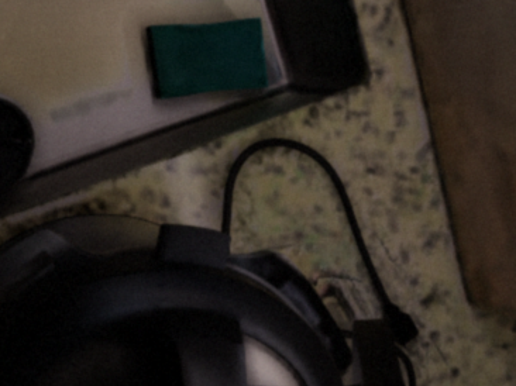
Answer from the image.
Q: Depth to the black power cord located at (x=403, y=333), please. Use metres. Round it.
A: From the viewpoint of this photo, the black power cord located at (x=403, y=333) is 0.73 m away.
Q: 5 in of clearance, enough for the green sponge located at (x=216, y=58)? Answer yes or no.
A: Yes.
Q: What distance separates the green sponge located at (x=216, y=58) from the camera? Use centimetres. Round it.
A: Looking through the camera, the green sponge located at (x=216, y=58) is about 76 cm away.
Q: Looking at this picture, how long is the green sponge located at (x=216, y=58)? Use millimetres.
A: Along its longest axis, the green sponge located at (x=216, y=58) measures 115 mm.
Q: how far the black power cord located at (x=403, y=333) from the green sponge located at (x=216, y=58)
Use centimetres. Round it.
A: Measured in 3D, the distance from the black power cord located at (x=403, y=333) to the green sponge located at (x=216, y=58) is 32 cm.
